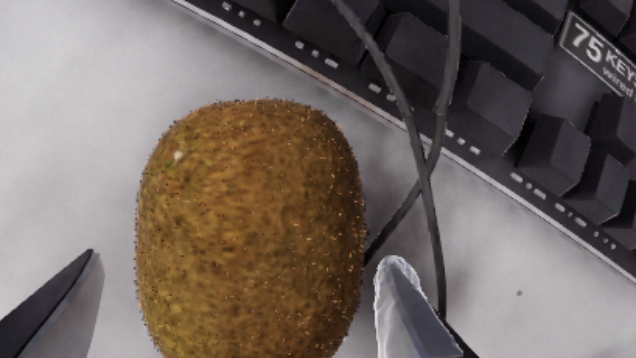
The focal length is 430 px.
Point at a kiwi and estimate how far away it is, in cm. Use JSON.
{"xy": [282, 203], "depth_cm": 7.9}
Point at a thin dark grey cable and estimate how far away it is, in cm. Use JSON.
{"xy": [448, 84], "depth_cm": 7.9}
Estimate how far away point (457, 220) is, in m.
0.130
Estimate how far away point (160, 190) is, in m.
0.085
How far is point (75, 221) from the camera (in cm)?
13.0
